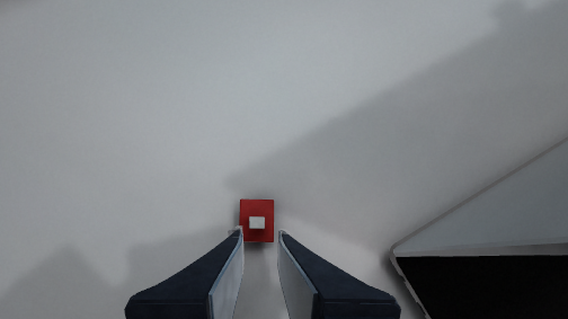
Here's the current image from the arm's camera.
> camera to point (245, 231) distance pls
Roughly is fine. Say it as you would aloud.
nineteen centimetres
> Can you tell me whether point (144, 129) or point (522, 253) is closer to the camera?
point (522, 253)
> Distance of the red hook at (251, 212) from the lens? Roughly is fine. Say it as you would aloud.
nineteen centimetres
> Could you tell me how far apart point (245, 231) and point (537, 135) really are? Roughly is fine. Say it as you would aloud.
twenty-four centimetres
